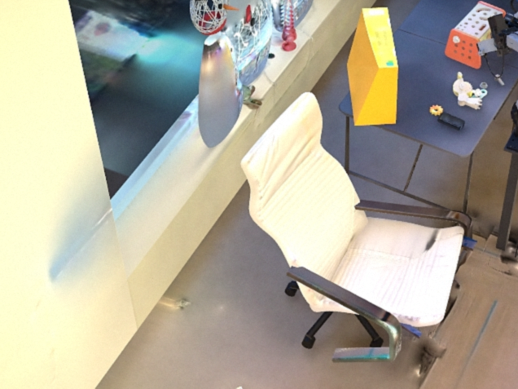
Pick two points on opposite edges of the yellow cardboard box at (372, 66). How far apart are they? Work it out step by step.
Actual size ≈ 48.8 cm
Opposite edges: (369, 8), (375, 124)
Apparent size = √((375 − 369)² + (124 − 8)²) = 116 px
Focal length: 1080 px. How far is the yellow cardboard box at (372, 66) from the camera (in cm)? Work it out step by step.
Distance from the camera = focal length × actual size ÷ apparent size = 1080 × 48.8 ÷ 116 = 454.3 cm
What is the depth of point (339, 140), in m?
5.388
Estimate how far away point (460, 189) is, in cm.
514.6
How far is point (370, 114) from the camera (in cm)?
442.1
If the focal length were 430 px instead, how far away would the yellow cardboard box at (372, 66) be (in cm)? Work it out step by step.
Distance from the camera = focal length × actual size ÷ apparent size = 430 × 48.8 ÷ 116 = 180.9 cm
